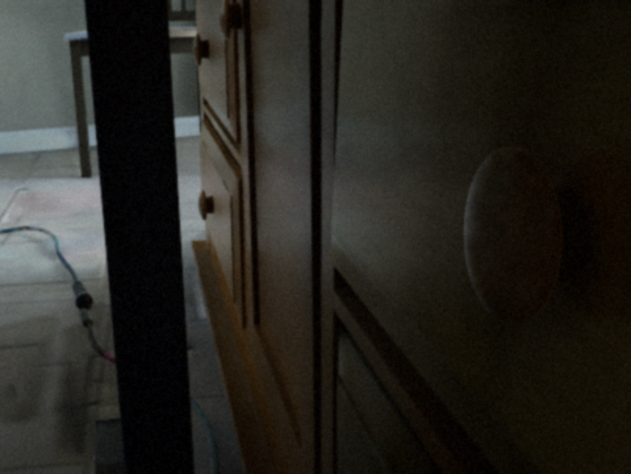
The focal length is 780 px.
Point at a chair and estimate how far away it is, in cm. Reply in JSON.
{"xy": [79, 46], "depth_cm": 249.0}
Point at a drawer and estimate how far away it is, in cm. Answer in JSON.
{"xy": [221, 213], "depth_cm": 107.5}
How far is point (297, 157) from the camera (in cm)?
55.8
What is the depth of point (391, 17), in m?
0.342
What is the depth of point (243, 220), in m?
0.929
